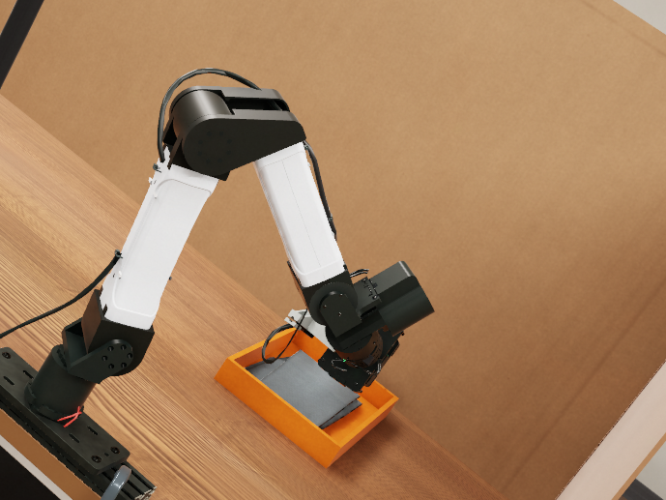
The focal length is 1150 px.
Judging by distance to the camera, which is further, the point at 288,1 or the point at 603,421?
the point at 288,1

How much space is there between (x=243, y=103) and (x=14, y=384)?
41.1 centimetres

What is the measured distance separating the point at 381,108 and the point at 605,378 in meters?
0.573

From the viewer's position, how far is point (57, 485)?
1276mm

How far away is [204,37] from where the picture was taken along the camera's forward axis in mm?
2034

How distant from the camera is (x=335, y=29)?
194.8 centimetres

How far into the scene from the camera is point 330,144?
1969mm

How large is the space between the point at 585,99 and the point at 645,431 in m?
0.680

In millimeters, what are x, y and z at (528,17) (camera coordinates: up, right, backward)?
(369, 310, -1834)

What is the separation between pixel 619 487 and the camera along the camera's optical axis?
114.4 cm

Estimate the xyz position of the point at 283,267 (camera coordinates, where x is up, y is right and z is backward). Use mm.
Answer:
(-31, -86, -2018)

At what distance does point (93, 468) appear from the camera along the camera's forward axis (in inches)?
49.12

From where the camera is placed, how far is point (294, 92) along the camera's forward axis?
1.984 m

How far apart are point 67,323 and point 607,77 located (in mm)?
903

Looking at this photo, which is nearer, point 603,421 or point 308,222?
point 308,222

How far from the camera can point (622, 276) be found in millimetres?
1817

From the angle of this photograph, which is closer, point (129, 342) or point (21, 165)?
point (129, 342)
